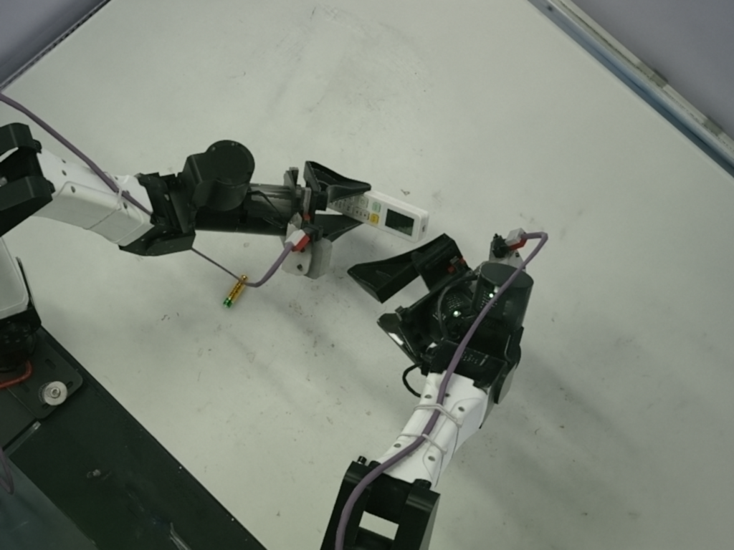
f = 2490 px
### Please report the distance between the lens and the white remote control at pixel 382,214. Roughly is fine. Write numbers in words.
two hundred eighty-two centimetres

### Guess how far the spot at 474,365 is from the lens. Roughly is fine. Write numbers in words.
two hundred fifty-one centimetres

### Could you estimate how far the spot at 415,360 is from the camera? Roughly is fine. Write numbers in words.
two hundred seventy centimetres

